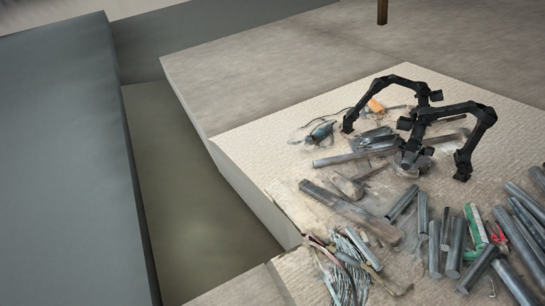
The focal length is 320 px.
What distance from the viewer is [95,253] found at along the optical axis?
1661mm

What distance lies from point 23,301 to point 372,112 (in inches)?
87.21

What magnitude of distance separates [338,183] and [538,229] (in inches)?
32.45

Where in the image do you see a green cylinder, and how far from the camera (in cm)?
(477, 236), 128.6 cm

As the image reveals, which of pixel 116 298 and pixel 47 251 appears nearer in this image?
pixel 116 298

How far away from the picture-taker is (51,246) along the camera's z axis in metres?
1.751

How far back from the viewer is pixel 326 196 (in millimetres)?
1609

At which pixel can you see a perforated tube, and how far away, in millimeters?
(541, 256), 1195 millimeters

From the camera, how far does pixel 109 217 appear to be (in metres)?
1.864

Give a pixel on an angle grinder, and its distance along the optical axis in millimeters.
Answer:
(326, 131), 2033 millimeters

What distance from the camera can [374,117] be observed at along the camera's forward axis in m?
2.154

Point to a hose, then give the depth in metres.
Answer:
[347, 270], 1.262 metres

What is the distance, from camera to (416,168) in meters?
1.634

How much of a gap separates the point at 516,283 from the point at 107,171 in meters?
2.326

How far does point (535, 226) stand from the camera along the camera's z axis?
1277 millimetres

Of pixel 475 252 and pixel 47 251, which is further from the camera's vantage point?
pixel 47 251

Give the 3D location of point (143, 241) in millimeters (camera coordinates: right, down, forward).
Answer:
(-688, 476, 1710)

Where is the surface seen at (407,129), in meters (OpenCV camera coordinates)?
(0.637, -0.109, 1.508)

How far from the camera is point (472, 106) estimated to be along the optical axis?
135.6 centimetres

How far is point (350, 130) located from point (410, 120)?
0.590m
